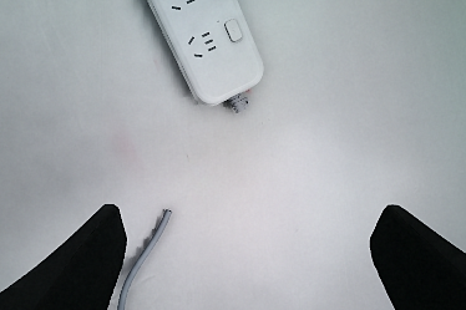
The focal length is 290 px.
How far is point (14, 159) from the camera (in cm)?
26.4
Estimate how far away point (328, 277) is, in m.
0.356
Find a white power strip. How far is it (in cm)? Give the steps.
Pixel: (203, 44)
Edge pixels: (175, 59), (247, 25)
Apparent size = √((247 - 175)² + (59 - 25)²) = 80 px
Actual size ≈ 7.3 cm
Depth = focal length × actual size / apparent size = 290 × 7.3 / 80 = 26.5 cm
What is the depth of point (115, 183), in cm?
28.6
